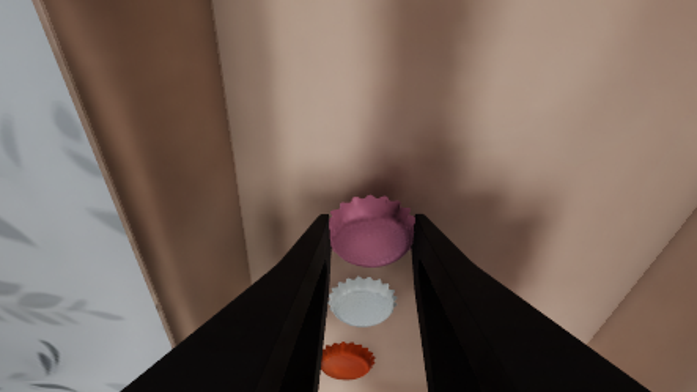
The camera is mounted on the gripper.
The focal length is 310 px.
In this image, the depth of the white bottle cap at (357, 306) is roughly 0.134 meters.
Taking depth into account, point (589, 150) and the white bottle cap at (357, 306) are 0.104 meters apart.
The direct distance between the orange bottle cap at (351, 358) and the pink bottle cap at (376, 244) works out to 0.086 meters.
